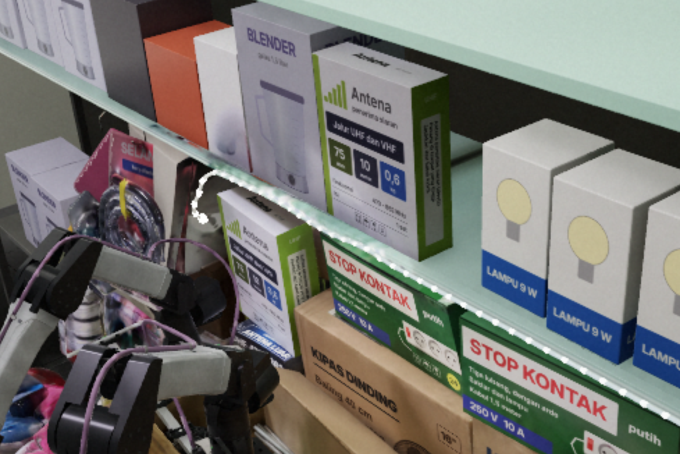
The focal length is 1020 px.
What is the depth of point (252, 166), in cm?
167.5
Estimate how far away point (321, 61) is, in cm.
139.1
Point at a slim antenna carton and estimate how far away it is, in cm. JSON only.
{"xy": [362, 110], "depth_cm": 135.9}
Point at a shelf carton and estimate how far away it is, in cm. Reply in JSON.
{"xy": [209, 56], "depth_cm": 164.3}
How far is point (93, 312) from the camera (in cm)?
234.7
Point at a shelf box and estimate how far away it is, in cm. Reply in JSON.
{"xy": [118, 41], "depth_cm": 189.9}
